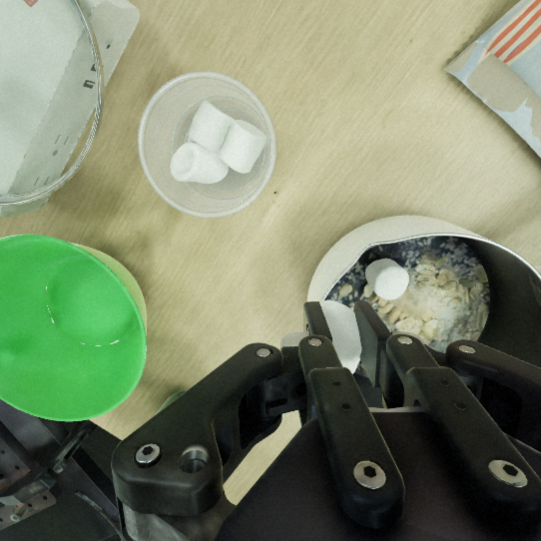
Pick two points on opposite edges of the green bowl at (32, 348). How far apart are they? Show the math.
True size: about 14.5 cm
Edges: (24, 412), (70, 242)
Apparent size = sqrt((70 - 24)^2 + (412 - 242)^2) = 176 px
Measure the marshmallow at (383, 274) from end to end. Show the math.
True size: about 3.6 cm
Edges: (371, 262), (402, 293)
Apparent size = sqrt((402 - 371)^2 + (293 - 262)^2) = 44 px
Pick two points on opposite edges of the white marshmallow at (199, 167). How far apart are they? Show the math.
True size: about 2.7 cm
Edges: (198, 182), (201, 145)
Apparent size = sqrt((201 - 198)^2 + (182 - 145)^2) = 37 px
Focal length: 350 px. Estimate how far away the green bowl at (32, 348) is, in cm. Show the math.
Depth = focal length * true size / apparent size = 350 * 14.5 / 176 = 28.8 cm
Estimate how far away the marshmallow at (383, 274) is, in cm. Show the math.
Depth = focal length * true size / apparent size = 350 * 3.6 / 44 = 28.6 cm
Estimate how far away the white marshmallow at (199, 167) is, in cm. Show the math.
Depth = focal length * true size / apparent size = 350 * 2.7 / 37 = 25.5 cm
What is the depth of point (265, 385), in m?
0.111
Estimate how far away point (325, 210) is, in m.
0.296
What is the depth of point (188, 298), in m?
0.328
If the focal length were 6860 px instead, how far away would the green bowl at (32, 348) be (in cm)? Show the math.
Depth = focal length * true size / apparent size = 6860 * 14.5 / 176 = 565.2 cm
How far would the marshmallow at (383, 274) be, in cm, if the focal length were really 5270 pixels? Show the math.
Depth = focal length * true size / apparent size = 5270 * 3.6 / 44 = 431.2 cm
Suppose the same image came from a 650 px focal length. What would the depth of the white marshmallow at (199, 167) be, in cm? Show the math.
Depth = focal length * true size / apparent size = 650 * 2.7 / 37 = 47.4 cm
